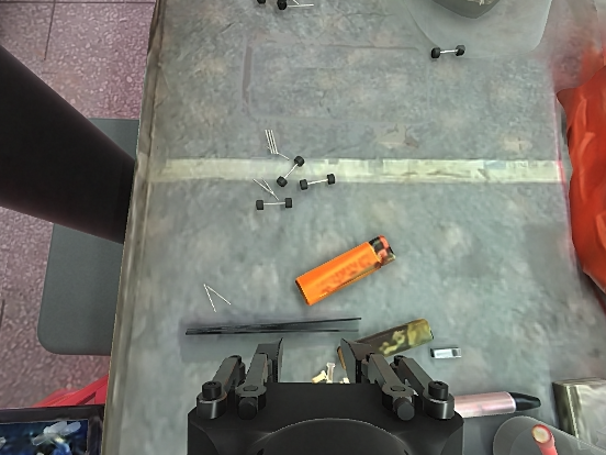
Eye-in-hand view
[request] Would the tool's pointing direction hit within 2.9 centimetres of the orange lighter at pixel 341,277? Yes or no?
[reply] No.
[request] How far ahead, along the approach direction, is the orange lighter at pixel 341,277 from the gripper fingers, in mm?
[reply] Measured along the approach axis, the fingertips are short of the orange lighter at pixel 341,277 by 35 millimetres.
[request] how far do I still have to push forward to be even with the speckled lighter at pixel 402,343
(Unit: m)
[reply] The remaining forward travel before the fingers are even with the speckled lighter at pixel 402,343 is 0.026 metres.
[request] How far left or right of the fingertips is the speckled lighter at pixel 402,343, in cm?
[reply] Lining my fingers up with the speckled lighter at pixel 402,343 takes a sideways move of 7.1 centimetres to the right.
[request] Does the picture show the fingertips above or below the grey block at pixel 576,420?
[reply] In the picture, the fingertips are above the grey block at pixel 576,420.
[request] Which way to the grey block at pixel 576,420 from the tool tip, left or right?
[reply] In this image, the grey block at pixel 576,420 sits on the gripper's right.
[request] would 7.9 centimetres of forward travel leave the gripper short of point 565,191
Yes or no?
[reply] No.
